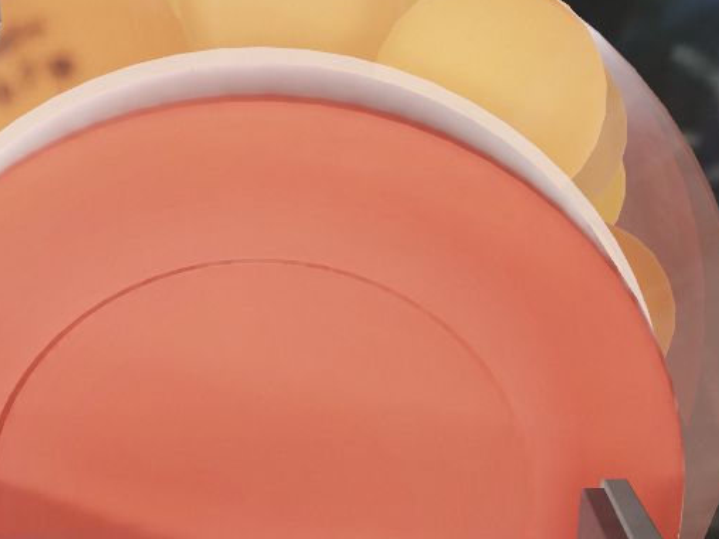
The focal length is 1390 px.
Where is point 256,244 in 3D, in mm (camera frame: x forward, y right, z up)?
(188, -14, 3)

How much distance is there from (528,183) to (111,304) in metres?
0.059

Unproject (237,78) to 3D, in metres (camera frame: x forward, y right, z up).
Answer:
(0.192, -0.017, 0.026)

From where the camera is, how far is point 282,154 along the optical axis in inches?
7.27

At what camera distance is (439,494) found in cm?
20.4

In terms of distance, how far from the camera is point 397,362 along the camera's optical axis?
0.197m

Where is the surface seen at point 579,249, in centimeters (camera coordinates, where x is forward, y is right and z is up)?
(19.2, 3.0, 0.3)

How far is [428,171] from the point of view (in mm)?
187

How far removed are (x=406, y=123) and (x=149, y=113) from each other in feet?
0.112

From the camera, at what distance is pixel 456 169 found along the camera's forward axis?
0.187 meters

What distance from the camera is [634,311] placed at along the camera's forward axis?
19.6 centimetres

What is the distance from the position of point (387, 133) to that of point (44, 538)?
7.8 centimetres

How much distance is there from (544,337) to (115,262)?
0.060 metres

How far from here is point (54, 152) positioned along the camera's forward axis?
183 millimetres

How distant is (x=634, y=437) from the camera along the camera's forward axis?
20.1 cm

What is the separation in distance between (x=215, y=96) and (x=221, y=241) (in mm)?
19

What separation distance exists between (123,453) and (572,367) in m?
0.065

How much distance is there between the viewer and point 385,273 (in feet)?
0.627
